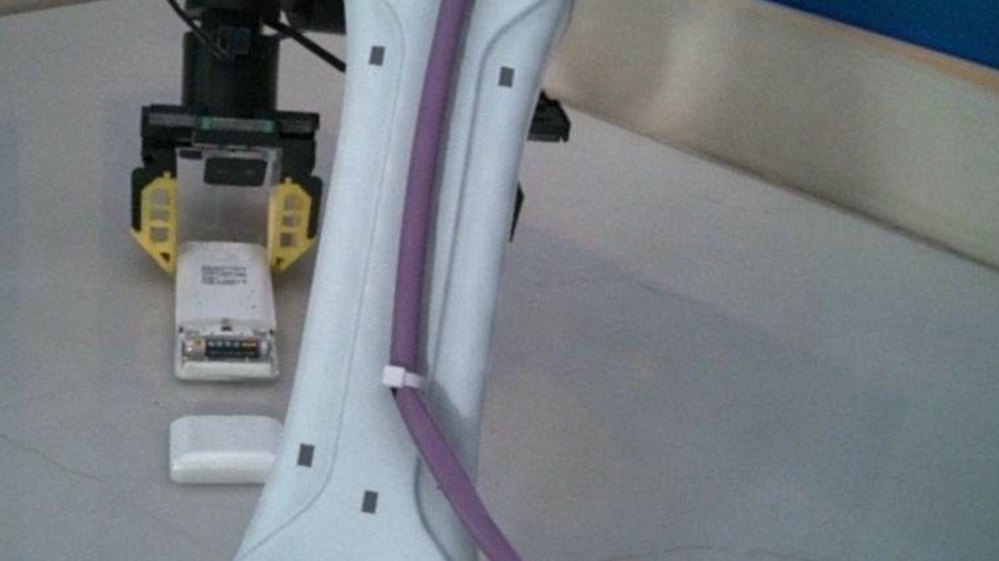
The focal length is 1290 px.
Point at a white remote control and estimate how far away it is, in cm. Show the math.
Location: (206, 273)
Endpoints: (175, 310), (274, 312)
Apparent span = sqrt((274 - 175)^2 + (312 - 310)^2) = 99 px
Actual span ≈ 5.4 cm
Distance = focal length * actual span / apparent span = 1290 * 5.4 / 99 = 70.4 cm
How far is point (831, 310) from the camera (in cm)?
83.4
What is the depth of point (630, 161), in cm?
102.7
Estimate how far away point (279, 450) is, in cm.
31.0
